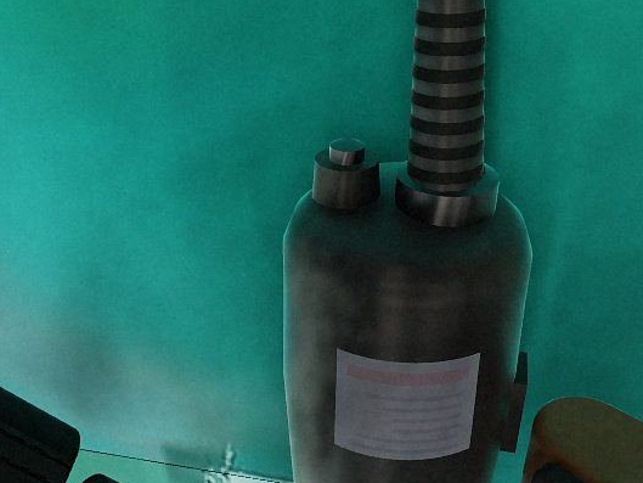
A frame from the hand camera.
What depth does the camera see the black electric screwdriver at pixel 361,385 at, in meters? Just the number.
0.101
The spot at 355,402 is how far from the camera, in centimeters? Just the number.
10.3
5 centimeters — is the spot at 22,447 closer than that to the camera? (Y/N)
N
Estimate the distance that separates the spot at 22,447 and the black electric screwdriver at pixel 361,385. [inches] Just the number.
2.0
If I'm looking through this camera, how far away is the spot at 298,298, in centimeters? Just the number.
10.4
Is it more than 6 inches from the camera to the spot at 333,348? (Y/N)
N
